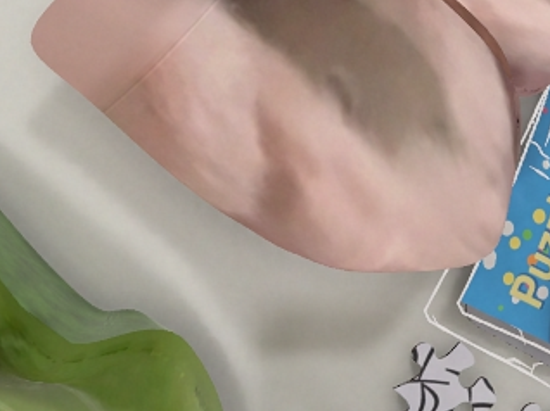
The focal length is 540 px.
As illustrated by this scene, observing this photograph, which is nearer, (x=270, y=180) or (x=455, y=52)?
(x=270, y=180)

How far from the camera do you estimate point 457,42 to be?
0.16 metres

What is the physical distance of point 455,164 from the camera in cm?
13.5

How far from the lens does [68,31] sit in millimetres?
150

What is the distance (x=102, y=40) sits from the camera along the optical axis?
0.15 meters

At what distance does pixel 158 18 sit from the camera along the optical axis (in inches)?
5.91

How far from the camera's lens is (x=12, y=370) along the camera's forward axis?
12.8 centimetres

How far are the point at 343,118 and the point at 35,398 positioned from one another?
12.5 cm

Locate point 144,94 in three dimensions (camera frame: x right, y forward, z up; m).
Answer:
(-0.038, 0.150, 0.032)

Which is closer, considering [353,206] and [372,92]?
[353,206]

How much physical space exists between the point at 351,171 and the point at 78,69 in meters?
0.09

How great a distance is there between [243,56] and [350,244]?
0.06 meters

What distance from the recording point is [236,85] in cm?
14.5

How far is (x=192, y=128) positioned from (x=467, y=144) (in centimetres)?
7.5

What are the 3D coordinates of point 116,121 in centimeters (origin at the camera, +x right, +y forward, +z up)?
(-4.7, 15.5, 2.5)

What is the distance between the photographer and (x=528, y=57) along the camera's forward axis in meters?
0.15

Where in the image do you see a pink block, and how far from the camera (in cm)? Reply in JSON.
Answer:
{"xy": [377, 116], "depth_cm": 14.7}
